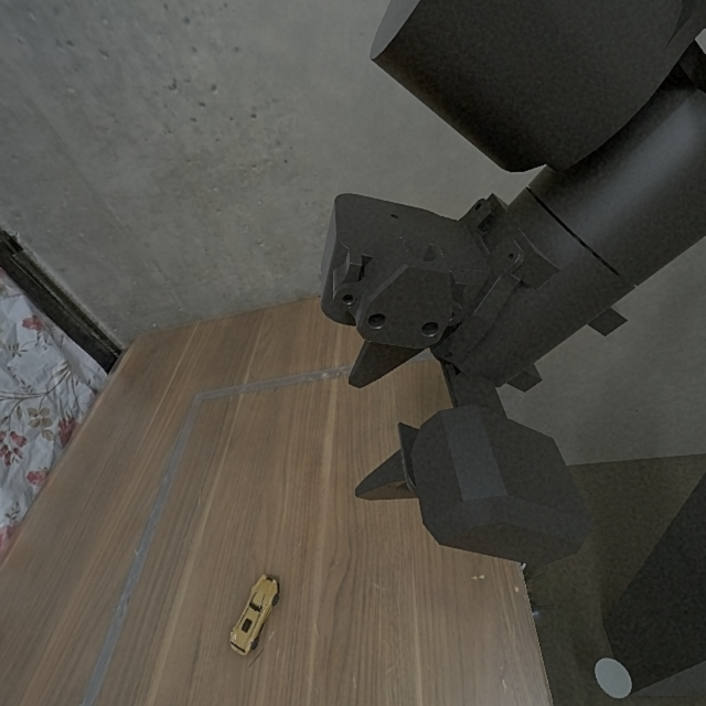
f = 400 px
1. Check whether the yellow toy car @ (247, 638) lies at a greater depth than pixel (63, 96).
A: No
B: Yes
A
2. In this picture, how far from the camera is pixel (236, 659)?
A: 421 millimeters
B: 840 millimeters
C: 105 millimeters
D: 210 millimeters
A
3. How far off is pixel (24, 226) from whoever took this picture?
A: 761 millimeters
B: 1475 millimeters
A
4. I'm trying to figure out how much farther back pixel (396, 125) is than pixel (405, 600). Any idea?
A: 316 millimeters
B: 189 millimeters
C: 527 millimeters
D: 881 millimeters
B
5. Compared to pixel (273, 449), how much farther from the lens is pixel (170, 389)?
A: 168 millimeters
B: 491 millimeters
C: 288 millimeters
A
